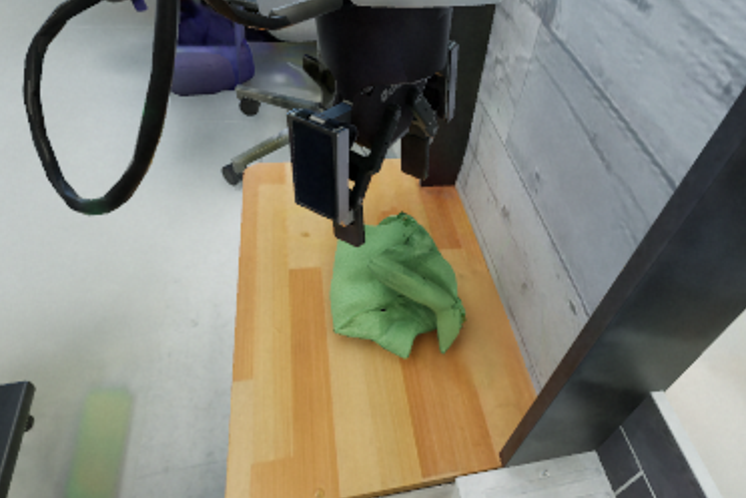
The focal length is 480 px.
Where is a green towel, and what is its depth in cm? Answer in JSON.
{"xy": [367, 304], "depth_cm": 42.0}
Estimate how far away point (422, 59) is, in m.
0.254
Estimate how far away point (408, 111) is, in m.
0.313
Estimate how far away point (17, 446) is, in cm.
78.0
